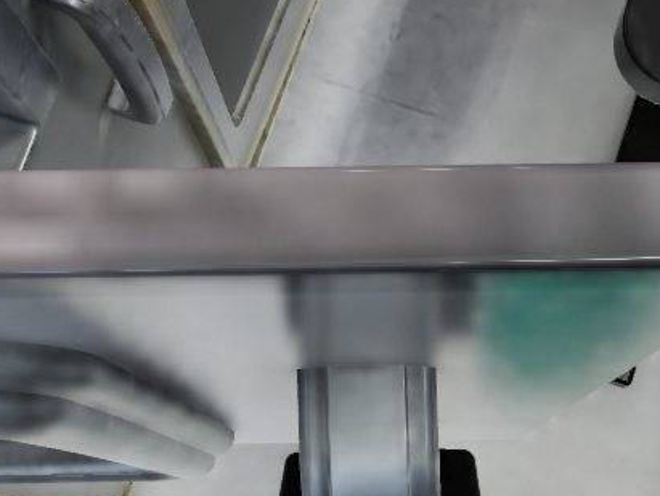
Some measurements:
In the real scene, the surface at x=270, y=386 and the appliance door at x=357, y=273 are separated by 9.1cm, point to point.
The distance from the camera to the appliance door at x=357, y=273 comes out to 10.7cm.
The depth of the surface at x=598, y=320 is 13.3cm.
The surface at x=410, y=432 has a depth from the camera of 17.1cm.
